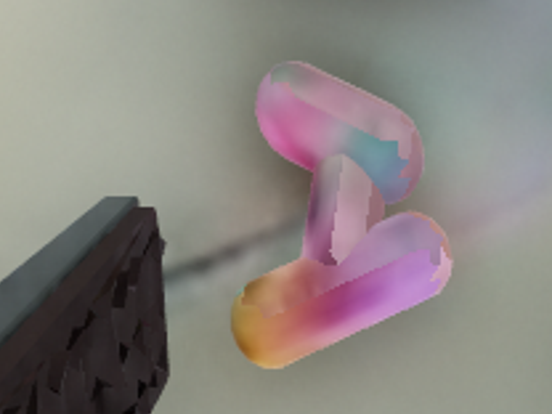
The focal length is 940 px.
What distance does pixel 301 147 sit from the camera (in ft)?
0.419

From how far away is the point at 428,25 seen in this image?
0.142m

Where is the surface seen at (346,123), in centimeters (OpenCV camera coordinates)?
(0.9, -1.1, 12.4)

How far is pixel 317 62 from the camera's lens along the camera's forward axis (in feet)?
0.467

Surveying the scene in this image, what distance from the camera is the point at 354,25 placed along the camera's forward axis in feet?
0.473

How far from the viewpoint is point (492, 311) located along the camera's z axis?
12.4 centimetres

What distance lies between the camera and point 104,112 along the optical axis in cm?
14.3

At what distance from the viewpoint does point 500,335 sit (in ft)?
0.403

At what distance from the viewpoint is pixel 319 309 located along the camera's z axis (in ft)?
0.384

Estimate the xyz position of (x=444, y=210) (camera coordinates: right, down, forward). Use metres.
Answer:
(0.024, 0.001, 0.131)

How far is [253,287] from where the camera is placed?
120 millimetres
